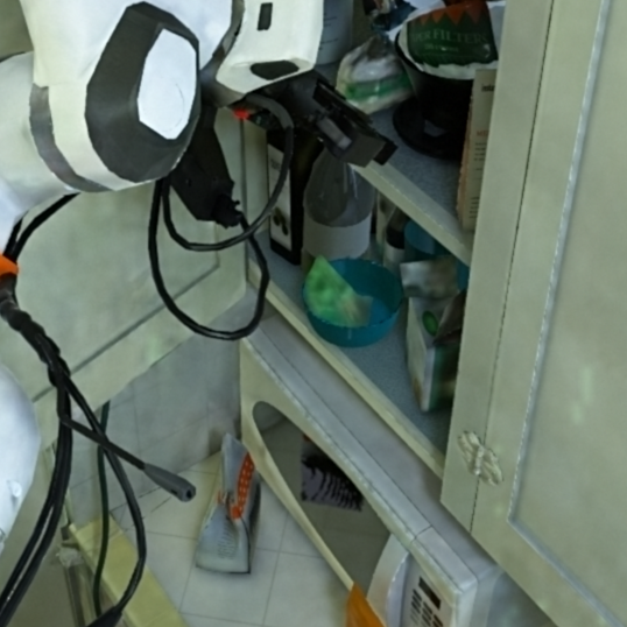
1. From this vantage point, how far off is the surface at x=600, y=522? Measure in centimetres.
101.8
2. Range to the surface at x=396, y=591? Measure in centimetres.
136.6
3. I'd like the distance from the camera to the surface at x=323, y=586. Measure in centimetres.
155.5
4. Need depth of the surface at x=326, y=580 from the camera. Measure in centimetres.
156.1
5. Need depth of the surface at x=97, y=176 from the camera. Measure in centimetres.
70.6
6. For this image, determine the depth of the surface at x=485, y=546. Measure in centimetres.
119.4
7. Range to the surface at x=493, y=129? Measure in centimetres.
90.0
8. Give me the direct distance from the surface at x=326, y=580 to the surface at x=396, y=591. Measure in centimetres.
21.3
